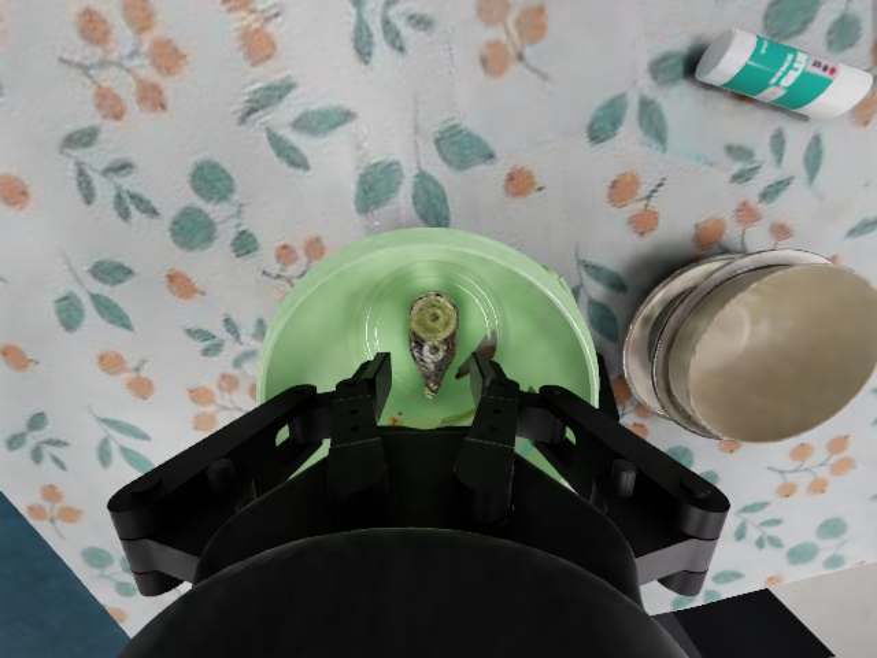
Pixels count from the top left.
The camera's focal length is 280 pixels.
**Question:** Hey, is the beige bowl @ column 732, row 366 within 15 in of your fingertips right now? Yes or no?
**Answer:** Yes

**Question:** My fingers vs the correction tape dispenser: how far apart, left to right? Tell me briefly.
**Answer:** That's 0.2 in left.

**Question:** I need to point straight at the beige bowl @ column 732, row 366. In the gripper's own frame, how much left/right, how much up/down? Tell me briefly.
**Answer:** The gripper should go 9.4 in right and 1.0 in down.

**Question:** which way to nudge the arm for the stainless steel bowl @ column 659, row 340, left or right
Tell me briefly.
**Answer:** Right for the stainless steel bowl @ column 659, row 340.

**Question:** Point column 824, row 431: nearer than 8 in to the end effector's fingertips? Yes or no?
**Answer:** No

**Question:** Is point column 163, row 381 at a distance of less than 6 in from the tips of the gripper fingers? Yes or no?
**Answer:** No

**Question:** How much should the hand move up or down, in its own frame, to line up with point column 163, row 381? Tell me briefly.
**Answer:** Shift 1.7 in down.

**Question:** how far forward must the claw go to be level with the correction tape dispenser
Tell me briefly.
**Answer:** 2.4 in from the fingertips.

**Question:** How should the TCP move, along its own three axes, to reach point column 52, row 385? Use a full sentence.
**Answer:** The gripper should go 12.7 in left, 1.8 in down and 3.0 in forward.

